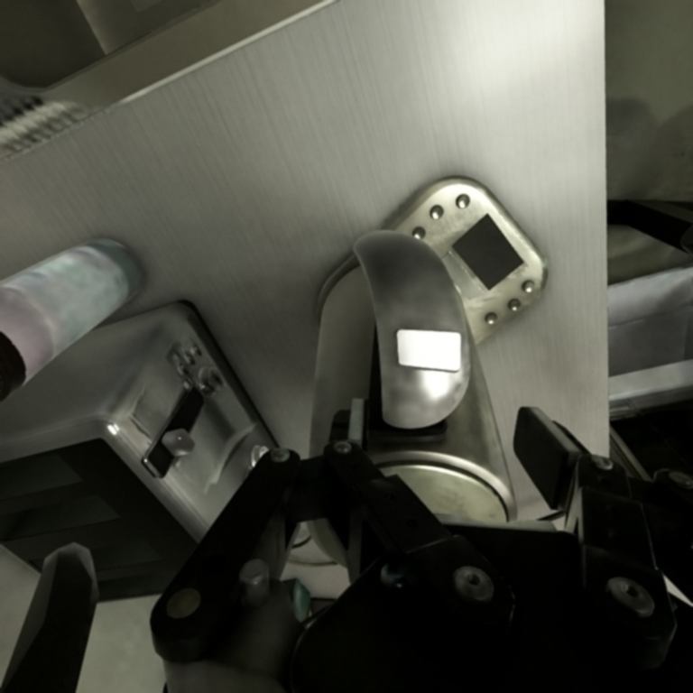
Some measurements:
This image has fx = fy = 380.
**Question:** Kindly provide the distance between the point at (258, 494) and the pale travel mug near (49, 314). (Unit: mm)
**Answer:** 286 mm

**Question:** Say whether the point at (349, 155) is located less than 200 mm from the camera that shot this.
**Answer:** nope

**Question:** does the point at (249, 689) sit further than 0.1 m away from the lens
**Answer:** nope

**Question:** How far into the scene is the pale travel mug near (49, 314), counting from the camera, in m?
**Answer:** 0.289 m

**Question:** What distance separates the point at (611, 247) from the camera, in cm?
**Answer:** 126.1 cm

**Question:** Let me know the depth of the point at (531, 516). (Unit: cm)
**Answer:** 58.2 cm

